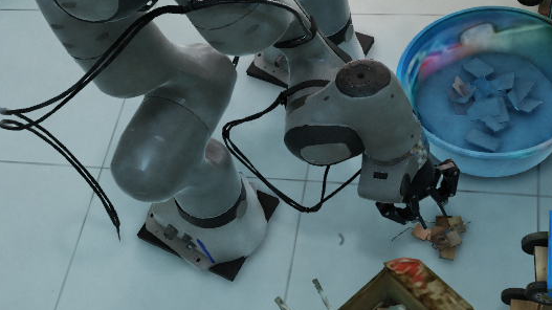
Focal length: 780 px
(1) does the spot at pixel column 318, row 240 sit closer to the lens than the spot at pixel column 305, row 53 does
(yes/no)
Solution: no
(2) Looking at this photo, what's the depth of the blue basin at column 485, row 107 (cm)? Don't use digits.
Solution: one hundred thirty-eight centimetres
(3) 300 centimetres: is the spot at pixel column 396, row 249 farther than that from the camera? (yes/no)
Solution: no
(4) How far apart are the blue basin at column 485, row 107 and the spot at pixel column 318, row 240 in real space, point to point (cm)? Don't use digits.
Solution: thirty-eight centimetres
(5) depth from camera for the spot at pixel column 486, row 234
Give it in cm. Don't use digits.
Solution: one hundred thirty-one centimetres
